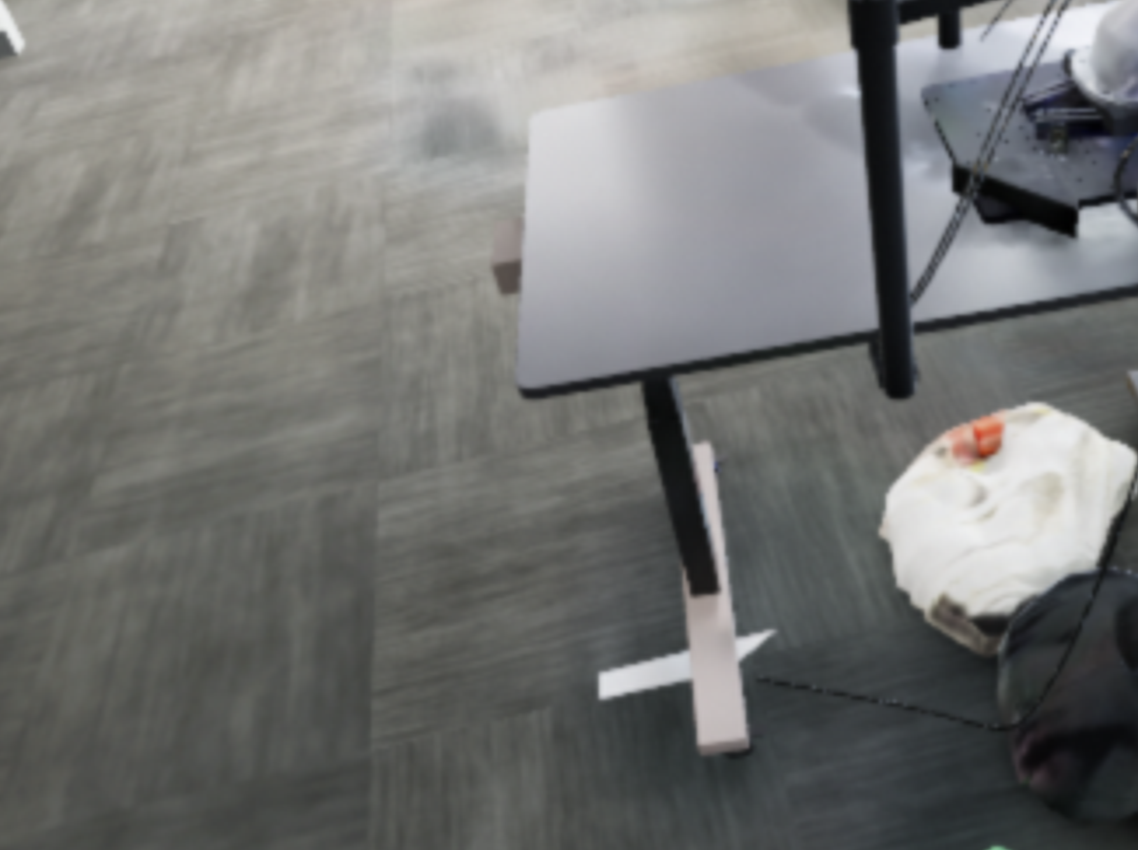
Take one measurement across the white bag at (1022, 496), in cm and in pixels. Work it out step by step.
Physical size ≈ 41.1 cm
Endpoints: (911, 596), (1095, 432)
Apparent size = sqrt((1095 - 911)^2 + (596 - 432)^2) = 246 px
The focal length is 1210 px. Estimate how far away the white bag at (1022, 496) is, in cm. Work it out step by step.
Distance from the camera = focal length * physical size / apparent size = 1210 * 41.1 / 246 = 202.2 cm
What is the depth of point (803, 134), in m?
1.522
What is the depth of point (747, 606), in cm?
195.0
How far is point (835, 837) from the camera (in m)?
1.631
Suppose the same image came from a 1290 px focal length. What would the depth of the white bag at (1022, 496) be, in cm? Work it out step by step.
Distance from the camera = focal length * physical size / apparent size = 1290 * 41.1 / 246 = 215.5 cm
